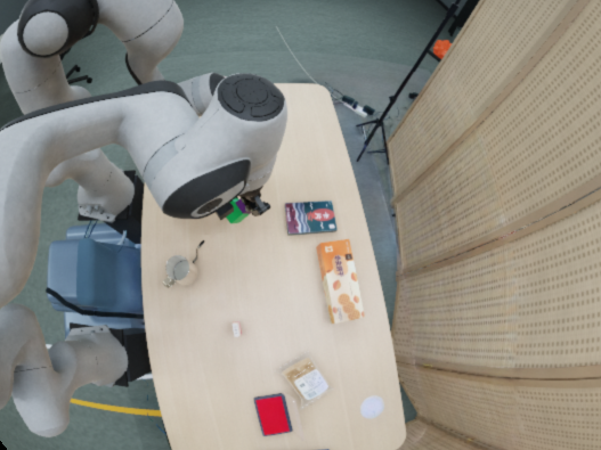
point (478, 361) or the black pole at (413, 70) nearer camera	Point (478, 361)
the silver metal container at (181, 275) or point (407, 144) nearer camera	The silver metal container at (181, 275)
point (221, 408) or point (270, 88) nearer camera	Point (270, 88)
